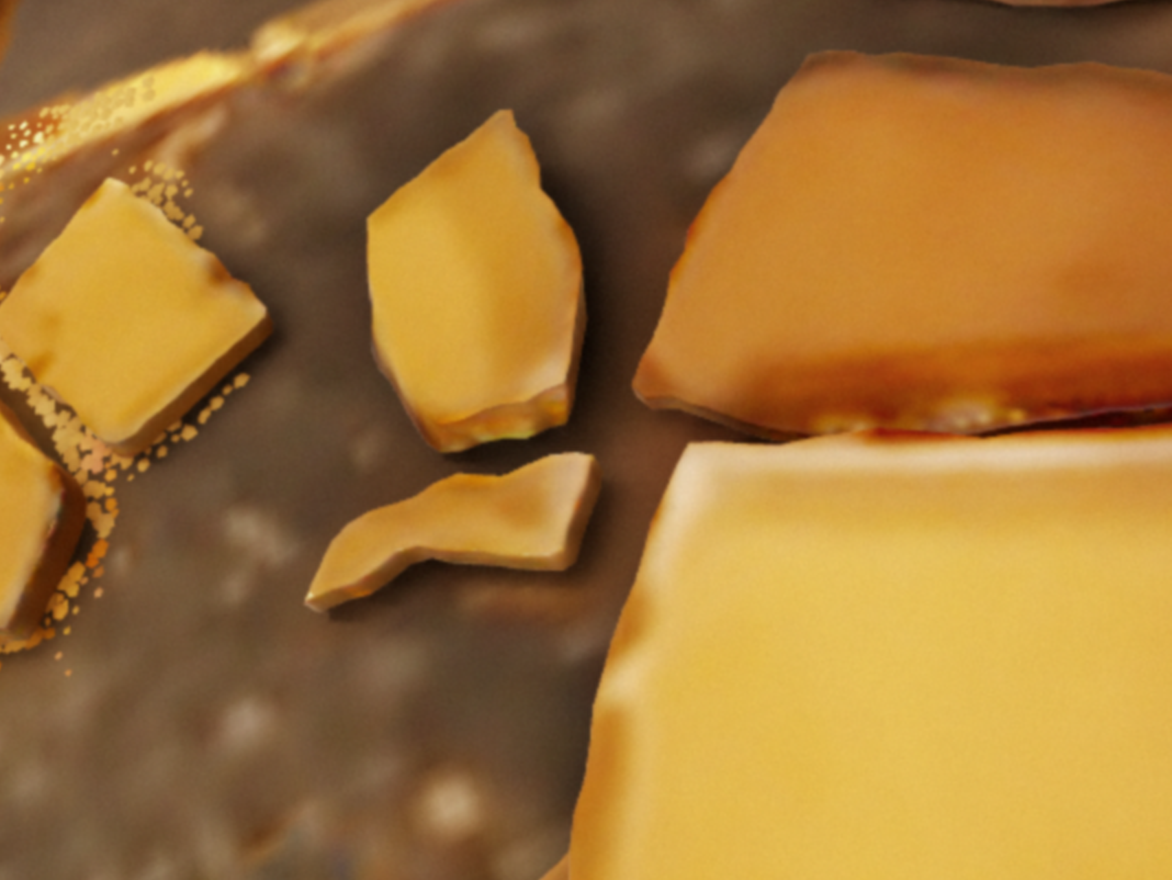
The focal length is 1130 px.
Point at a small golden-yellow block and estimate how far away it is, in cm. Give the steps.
Pixel: (75, 323)
Edges: (57, 400), (198, 246)
Span in pixels = sqrt((198 - 57)^2 + (400 - 246)^2) = 209 px
Real span ≈ 2.6 cm
Depth = focal length * real span / span in pixels = 1130 * 2.6 / 209 = 14.1 cm
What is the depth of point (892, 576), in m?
0.079
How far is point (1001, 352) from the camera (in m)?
0.096
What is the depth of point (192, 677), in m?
0.118
